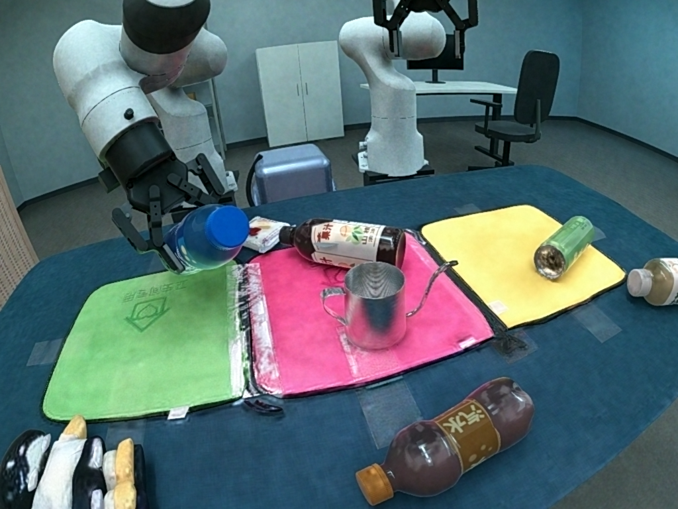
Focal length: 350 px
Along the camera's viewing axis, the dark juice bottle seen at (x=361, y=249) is 18 inches out.
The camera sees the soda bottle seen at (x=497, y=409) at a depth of 9 inches.
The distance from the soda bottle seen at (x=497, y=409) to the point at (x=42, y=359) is 23 inches.
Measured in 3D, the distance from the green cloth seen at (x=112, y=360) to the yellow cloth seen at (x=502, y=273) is 22 inches.
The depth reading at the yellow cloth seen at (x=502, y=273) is 19 inches.
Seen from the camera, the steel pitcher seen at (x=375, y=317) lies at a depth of 14 inches.
